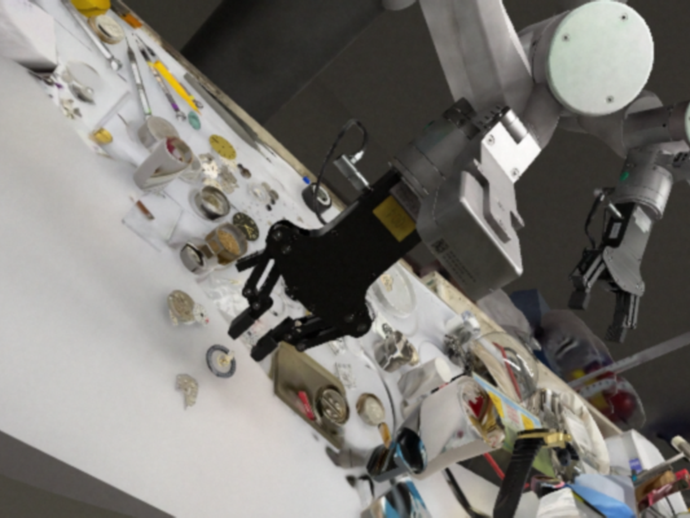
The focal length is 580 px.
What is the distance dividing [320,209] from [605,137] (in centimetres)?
45.4

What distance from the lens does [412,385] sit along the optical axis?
55.7 cm

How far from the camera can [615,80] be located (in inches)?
12.35

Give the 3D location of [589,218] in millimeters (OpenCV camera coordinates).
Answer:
(301, -50, 714)

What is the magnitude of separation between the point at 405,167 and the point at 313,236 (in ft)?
0.229

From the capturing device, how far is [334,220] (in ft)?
1.212

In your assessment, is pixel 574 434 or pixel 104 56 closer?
pixel 104 56

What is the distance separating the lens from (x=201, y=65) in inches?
32.67

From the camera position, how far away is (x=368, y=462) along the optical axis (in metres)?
0.472

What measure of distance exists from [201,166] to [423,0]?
0.231m

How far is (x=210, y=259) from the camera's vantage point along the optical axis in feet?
1.464

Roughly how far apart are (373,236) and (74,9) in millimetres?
338

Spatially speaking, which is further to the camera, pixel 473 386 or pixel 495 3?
pixel 473 386

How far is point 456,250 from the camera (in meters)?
0.225

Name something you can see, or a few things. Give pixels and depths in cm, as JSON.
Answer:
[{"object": "olive tray", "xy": [330, 405], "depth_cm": 46.4}, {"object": "screwdriver", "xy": [159, 80], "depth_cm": 52.5}, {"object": "clear dome", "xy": [522, 368], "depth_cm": 66.5}, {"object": "white box", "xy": [30, 39], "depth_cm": 41.3}]

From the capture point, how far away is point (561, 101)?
1.034 ft

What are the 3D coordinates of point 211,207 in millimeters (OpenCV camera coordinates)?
(-112, -43, 484)

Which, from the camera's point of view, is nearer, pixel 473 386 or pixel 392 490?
pixel 392 490
